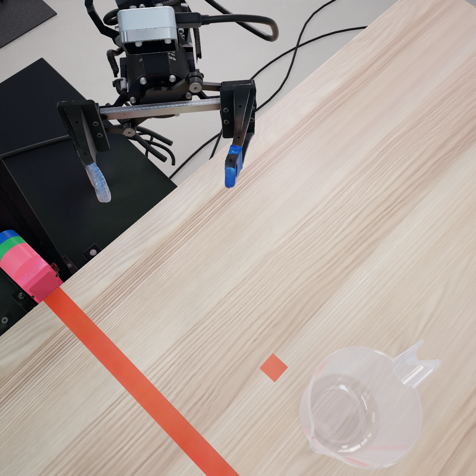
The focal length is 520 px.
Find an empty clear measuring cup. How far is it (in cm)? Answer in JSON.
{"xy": [341, 402], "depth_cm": 49.1}
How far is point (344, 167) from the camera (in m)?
0.596
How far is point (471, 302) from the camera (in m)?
0.543
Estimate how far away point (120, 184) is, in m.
0.818
